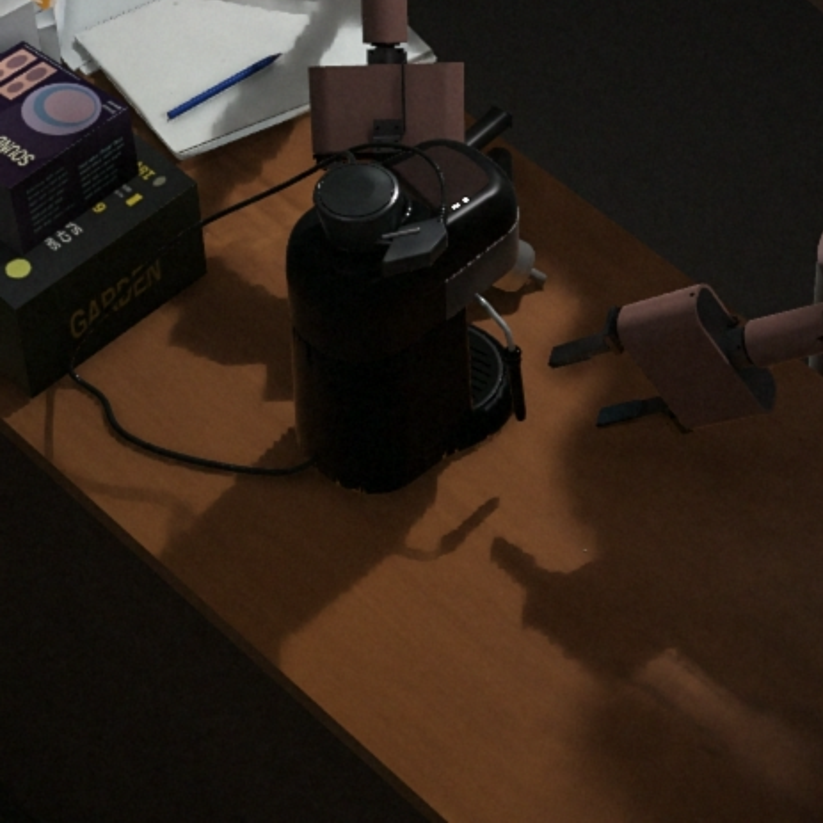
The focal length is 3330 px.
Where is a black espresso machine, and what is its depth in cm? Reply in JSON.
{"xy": [399, 374], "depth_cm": 299.0}
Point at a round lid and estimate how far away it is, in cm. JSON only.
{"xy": [345, 192], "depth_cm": 289.3}
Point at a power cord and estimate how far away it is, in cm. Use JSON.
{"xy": [231, 466], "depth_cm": 311.3}
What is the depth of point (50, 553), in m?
3.40
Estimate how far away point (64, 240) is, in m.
3.15
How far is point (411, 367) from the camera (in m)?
3.00
